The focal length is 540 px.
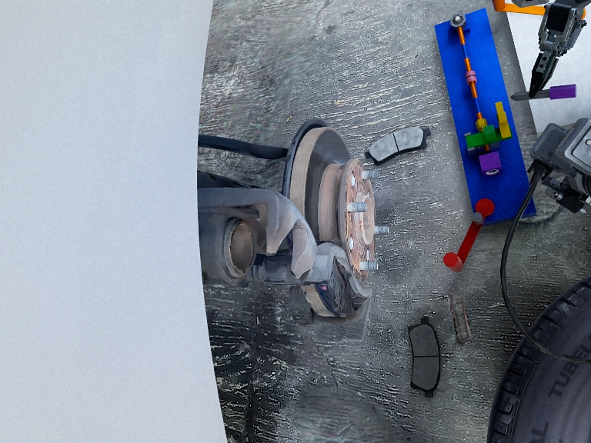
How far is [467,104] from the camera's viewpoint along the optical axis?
3.136ft

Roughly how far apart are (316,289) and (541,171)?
283 mm

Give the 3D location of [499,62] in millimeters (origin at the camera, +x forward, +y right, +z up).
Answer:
(951, 358, 279)

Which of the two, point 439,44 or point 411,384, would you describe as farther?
point 439,44

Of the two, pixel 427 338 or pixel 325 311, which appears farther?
pixel 427 338

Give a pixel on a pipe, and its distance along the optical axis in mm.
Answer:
[454,27], 980 mm

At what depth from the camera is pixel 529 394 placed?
0.66 metres

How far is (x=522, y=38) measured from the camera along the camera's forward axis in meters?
0.95

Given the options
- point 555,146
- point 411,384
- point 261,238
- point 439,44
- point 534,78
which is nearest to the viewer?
point 261,238

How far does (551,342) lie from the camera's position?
664mm

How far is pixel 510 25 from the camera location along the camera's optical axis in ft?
3.15

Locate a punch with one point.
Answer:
(546, 93)

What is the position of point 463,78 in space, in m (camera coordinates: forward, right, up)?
(0.972, 0.302, 0.256)

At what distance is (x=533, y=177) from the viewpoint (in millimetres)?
607

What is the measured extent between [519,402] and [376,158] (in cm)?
50.6

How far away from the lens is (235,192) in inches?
18.54

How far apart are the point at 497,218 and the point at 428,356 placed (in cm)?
25.3

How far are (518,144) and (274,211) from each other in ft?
1.98

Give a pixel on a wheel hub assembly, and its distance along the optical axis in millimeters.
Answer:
(246, 228), 526 millimeters

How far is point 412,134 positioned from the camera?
1.00 metres
